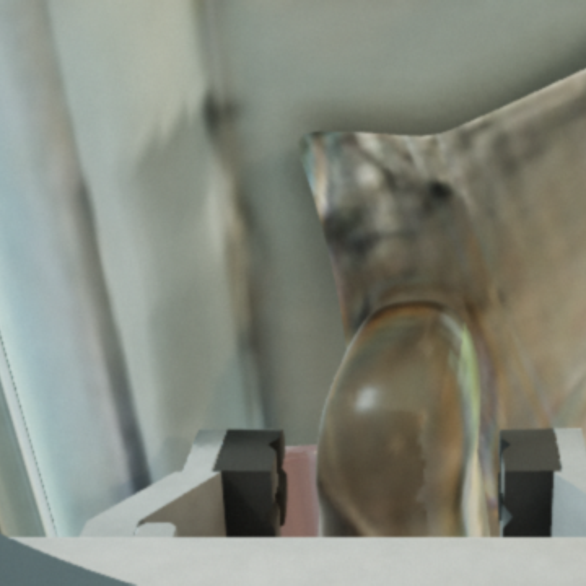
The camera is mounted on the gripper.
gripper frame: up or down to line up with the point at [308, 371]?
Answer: down
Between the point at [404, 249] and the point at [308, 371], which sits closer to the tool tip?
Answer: point at [404, 249]
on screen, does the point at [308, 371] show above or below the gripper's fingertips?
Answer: above
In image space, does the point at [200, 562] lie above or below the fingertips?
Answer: below
